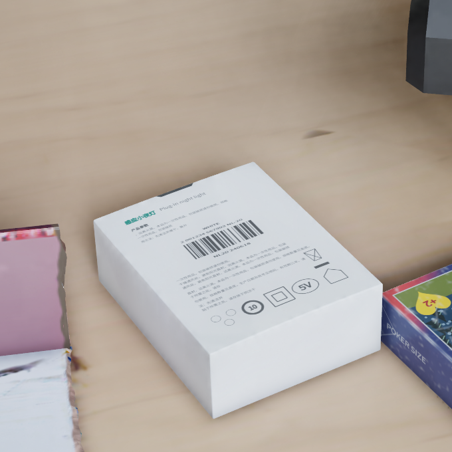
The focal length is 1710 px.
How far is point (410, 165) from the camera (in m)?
0.599
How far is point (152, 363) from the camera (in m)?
0.518
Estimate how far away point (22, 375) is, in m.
0.512
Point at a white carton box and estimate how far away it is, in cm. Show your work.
Pixel: (228, 261)
Opposite edges: (136, 326), (339, 242)
Apparent size = √((339 - 136)² + (326 - 242)²) = 220 px
True size ≈ 6.7 cm
Depth = focal length · true size / apparent size = 1710 · 6.7 / 220 = 52.1 cm
